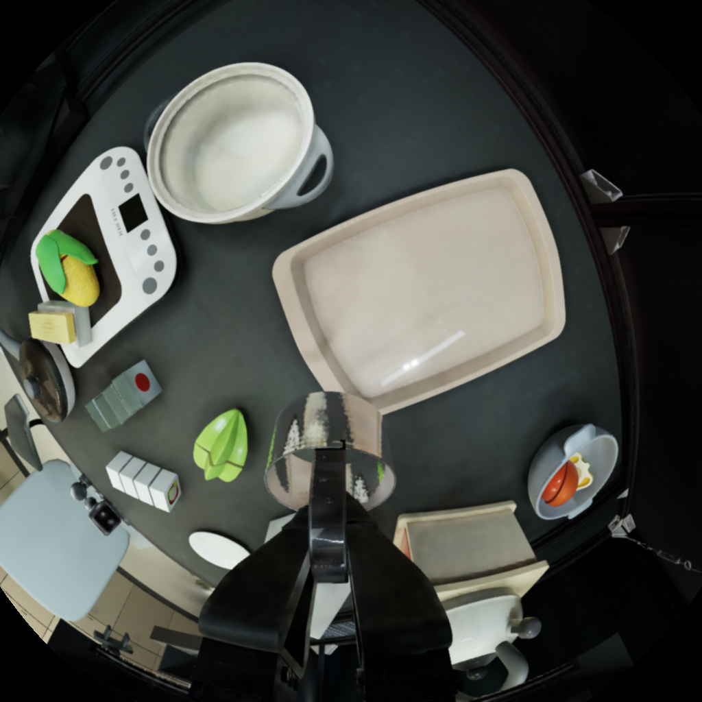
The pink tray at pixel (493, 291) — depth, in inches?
8.3 inches
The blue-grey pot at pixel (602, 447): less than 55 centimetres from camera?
yes
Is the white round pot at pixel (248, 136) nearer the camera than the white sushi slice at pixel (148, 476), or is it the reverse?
the white round pot
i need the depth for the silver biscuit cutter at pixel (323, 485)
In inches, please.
3.5 inches
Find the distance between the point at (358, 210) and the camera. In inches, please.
7.7 inches
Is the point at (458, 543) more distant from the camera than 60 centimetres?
no
